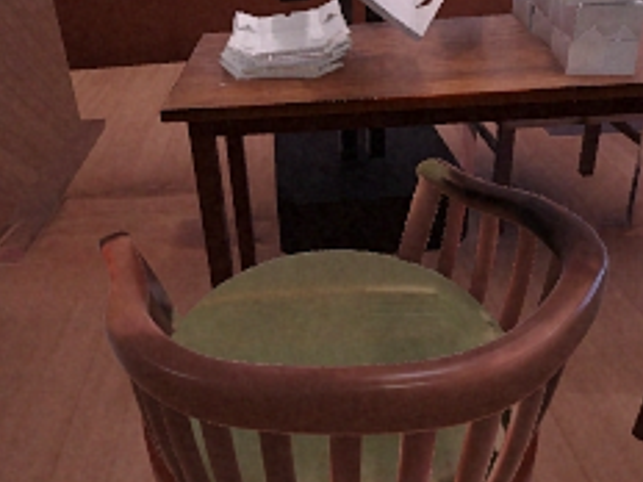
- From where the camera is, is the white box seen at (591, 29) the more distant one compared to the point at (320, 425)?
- Yes.
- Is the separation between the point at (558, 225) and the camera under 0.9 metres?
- Yes.
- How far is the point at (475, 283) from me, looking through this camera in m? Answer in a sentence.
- That's 1.00 metres.
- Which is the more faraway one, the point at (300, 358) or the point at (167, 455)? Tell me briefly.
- The point at (300, 358).
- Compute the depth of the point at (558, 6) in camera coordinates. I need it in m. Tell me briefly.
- About 1.17 metres from the camera.
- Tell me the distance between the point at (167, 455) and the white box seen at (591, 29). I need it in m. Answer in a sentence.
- They're about 1.01 metres apart.
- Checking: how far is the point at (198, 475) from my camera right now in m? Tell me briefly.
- Roughly 0.67 metres from the viewpoint.
